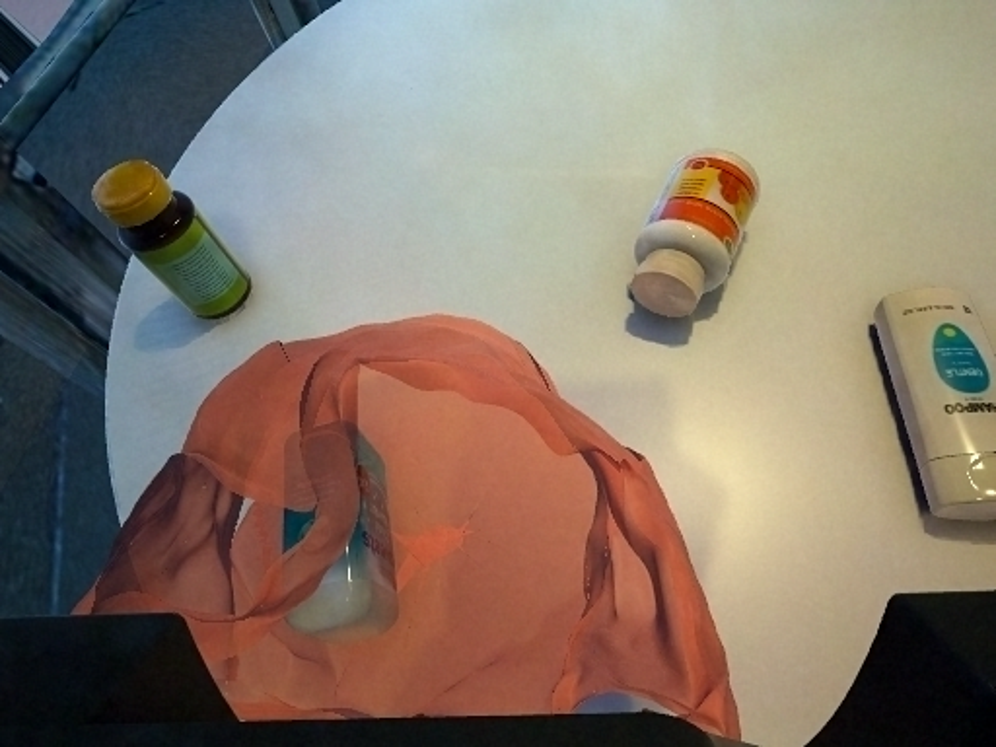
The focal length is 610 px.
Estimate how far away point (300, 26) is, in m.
1.47
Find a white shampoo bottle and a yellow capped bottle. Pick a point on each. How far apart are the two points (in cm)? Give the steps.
White shampoo bottle: at (960, 362), depth ~ 30.3 cm
Yellow capped bottle: at (185, 248), depth ~ 38.5 cm
Gap in the image plane ~ 43.1 cm
Depth gap = 38.5 - 30.3 = 8.2 cm
Total distance = sqrt(gap in the image plane**2 + depth gap**2) = sqrt(43.1**2 + 8.2**2) = 43.9 cm
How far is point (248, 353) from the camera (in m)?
0.42
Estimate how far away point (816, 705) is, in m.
0.27
